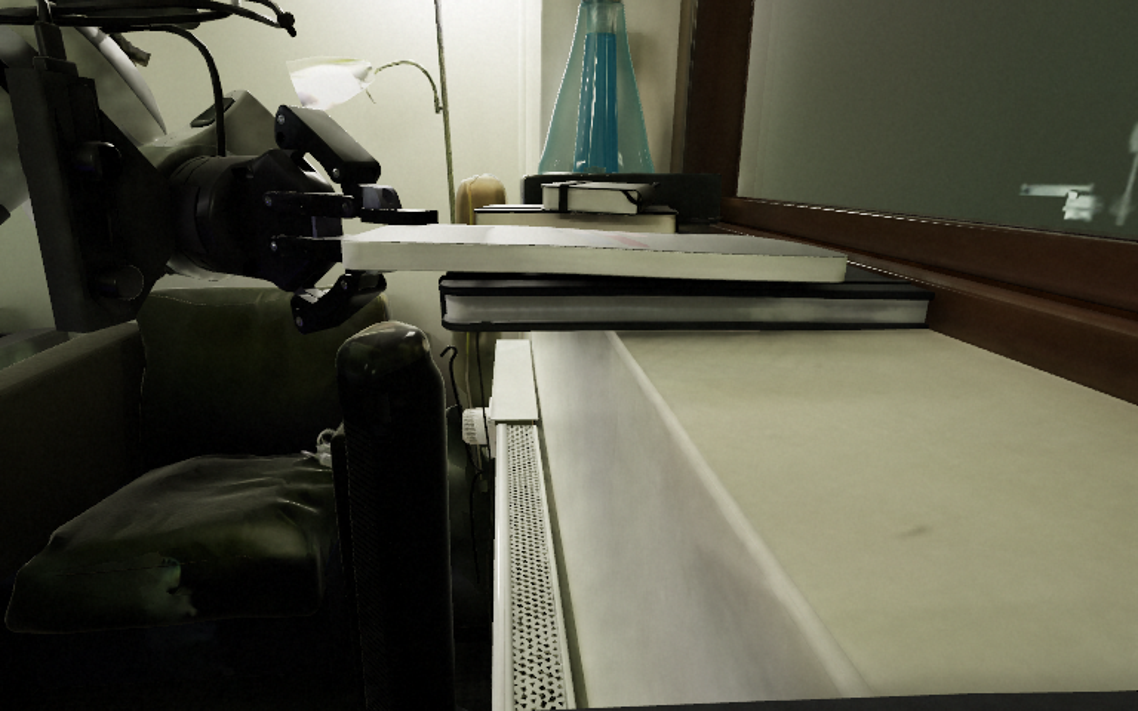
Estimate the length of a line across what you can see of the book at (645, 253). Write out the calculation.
Real span ~ 18.8 cm
Opposite edges: (342, 245), (847, 259)
Span in pixels = sqrt((847 - 342)**2 + (259 - 245)**2) = 505 px
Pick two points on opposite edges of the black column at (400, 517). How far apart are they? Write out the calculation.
Real span ~ 16.3 cm
Opposite edges: (351, 522), (448, 514)
Span in pixels = sqrt((448 - 351)**2 + (522 - 514)**2) = 97 px
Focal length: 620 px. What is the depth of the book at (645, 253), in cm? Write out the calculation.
Depth = focal length * real span / span in pixels = 620 * 18.8 / 505 = 23.1 cm
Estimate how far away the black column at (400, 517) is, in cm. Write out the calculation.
Depth = focal length * real span / span in pixels = 620 * 16.3 / 97 = 104.2 cm
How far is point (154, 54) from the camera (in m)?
1.57
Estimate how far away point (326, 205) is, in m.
0.34
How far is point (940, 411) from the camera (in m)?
0.17
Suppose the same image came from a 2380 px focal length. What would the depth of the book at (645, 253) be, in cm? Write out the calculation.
Depth = focal length * real span / span in pixels = 2380 * 18.8 / 505 = 88.6 cm
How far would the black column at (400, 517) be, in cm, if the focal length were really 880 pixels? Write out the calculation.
Depth = focal length * real span / span in pixels = 880 * 16.3 / 97 = 147.9 cm
